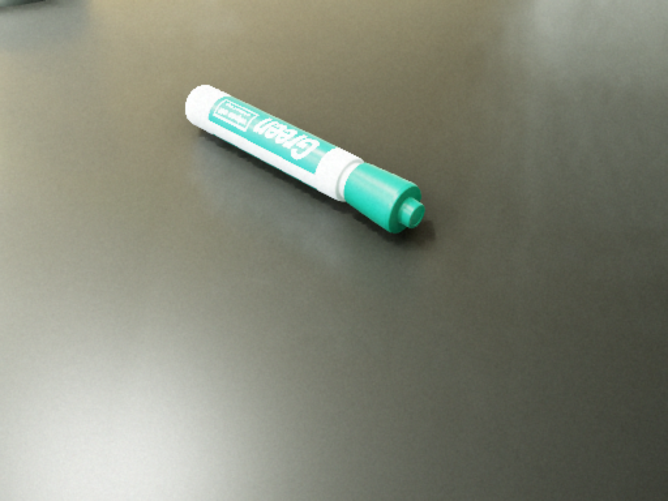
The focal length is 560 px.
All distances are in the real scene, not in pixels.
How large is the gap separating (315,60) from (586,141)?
15.1 centimetres

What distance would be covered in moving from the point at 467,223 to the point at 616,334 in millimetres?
62

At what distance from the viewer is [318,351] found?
0.157 metres

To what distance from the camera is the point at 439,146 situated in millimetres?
241

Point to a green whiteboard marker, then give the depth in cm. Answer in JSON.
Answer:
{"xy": [222, 123], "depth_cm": 23.2}

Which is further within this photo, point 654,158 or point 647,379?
point 654,158

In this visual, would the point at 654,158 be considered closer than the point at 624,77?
Yes

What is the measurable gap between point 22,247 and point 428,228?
0.140 m

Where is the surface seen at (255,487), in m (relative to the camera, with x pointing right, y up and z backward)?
(-0.018, -0.054, -0.127)

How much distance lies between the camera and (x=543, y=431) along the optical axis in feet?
0.450

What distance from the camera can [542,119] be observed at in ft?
0.848

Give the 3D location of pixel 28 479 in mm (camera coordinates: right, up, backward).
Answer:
(-70, -53, -129)

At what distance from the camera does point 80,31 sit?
0.355 m

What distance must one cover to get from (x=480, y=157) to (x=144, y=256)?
0.139 m

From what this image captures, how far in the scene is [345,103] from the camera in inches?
10.76

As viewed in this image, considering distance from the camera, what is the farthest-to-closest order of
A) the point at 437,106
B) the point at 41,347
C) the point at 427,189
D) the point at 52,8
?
1. the point at 52,8
2. the point at 437,106
3. the point at 427,189
4. the point at 41,347

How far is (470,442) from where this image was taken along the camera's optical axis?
13.5cm

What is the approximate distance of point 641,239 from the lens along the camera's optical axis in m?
0.192
